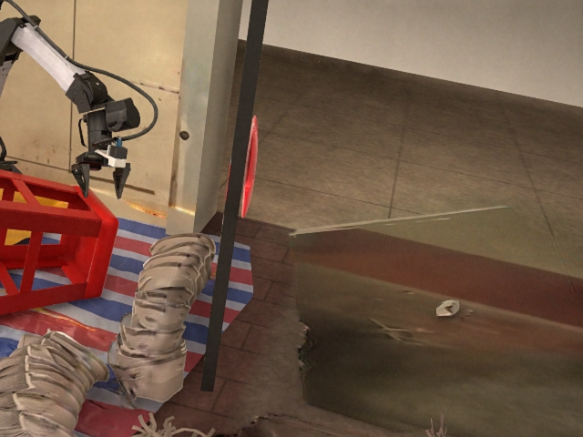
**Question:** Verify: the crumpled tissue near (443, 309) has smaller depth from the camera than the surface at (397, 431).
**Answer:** no

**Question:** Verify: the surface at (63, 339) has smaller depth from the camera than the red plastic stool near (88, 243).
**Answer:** yes

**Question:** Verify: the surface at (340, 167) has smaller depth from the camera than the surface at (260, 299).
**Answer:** no

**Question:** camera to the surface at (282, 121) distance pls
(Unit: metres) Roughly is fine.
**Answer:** 3.3 metres

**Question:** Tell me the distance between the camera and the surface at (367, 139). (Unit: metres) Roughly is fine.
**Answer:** 3.3 metres

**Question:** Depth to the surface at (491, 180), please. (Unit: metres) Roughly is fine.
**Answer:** 3.0 metres

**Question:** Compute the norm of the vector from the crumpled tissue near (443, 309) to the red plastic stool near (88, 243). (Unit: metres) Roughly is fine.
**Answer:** 0.9 metres

